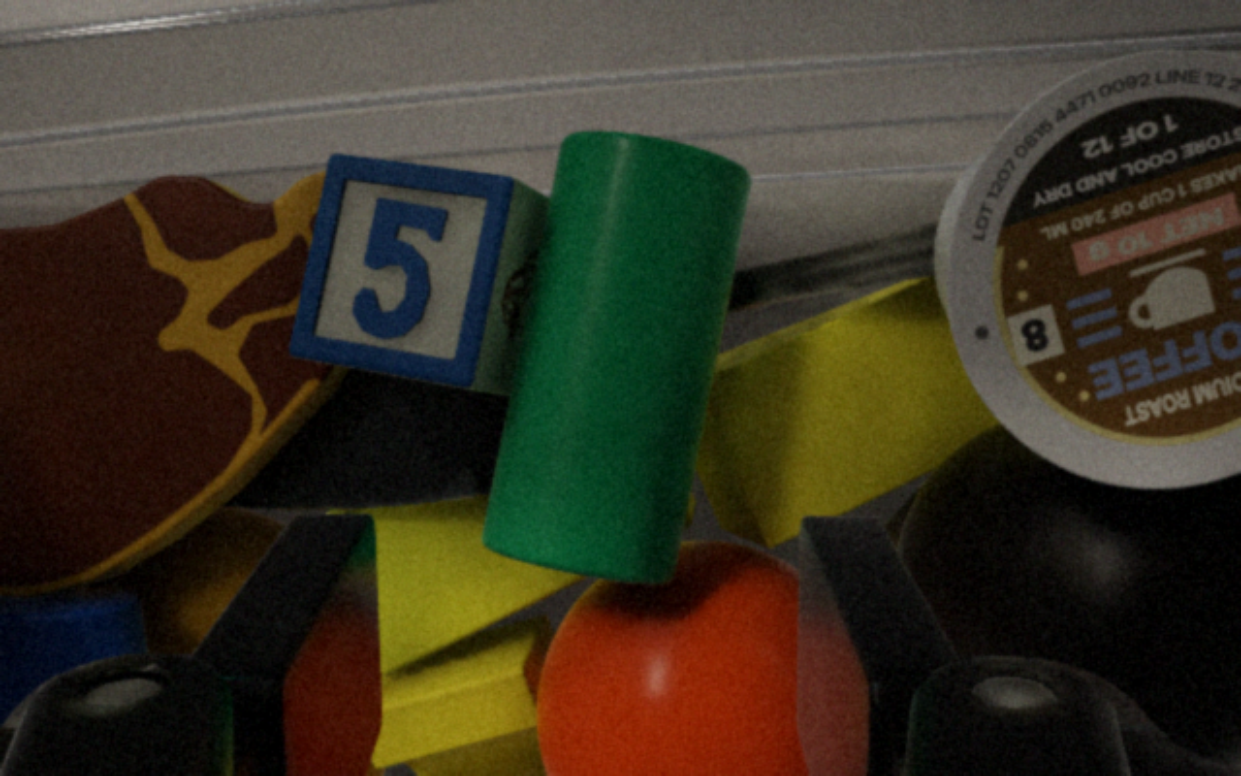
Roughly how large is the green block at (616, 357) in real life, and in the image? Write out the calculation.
Actual size: about 6.0 cm
Opposite edges: (574, 573), (661, 137)
Size in the image = sqrt((661 - 574)^2 + (573 - 137)^2) = 445 px
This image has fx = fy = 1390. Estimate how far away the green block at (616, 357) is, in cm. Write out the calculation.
Distance = focal length * actual size / size in the image = 1390 * 6.0 / 445 = 18.7 cm
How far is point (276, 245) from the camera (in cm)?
22.2
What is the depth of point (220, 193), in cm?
22.3
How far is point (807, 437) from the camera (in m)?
0.211
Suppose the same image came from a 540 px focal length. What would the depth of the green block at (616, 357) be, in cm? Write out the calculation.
Distance = focal length * actual size / size in the image = 540 * 6.0 / 445 = 7.3 cm
